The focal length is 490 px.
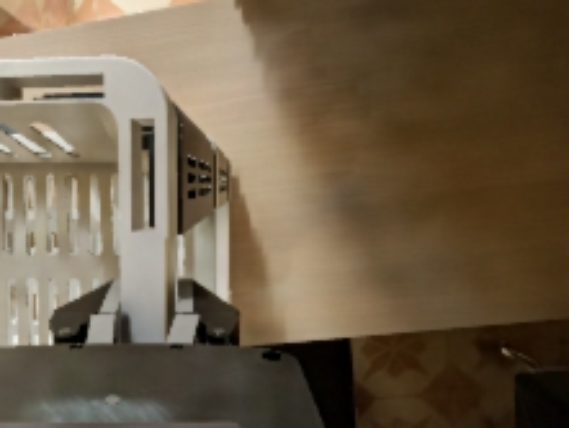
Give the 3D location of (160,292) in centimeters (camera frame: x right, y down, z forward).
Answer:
(-4.9, 3.0, 17.2)

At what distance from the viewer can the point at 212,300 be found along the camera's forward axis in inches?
7.04

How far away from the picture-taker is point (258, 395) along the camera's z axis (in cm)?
9.4

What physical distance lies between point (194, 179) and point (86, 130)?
8.6 cm

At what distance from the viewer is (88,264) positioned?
24.5 centimetres

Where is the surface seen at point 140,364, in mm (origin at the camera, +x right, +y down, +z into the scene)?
(-34, 34, 101)

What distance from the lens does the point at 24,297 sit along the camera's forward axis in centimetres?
24.2

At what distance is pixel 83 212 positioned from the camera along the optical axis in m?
0.244

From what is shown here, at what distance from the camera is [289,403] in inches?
3.67

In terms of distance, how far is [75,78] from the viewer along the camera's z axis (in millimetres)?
173

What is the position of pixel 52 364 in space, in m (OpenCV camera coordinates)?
(-0.053, 0.034, 0.097)

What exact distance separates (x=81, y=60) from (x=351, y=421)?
128.3cm

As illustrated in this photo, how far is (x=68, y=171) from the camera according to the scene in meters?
0.242

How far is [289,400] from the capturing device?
0.308 ft
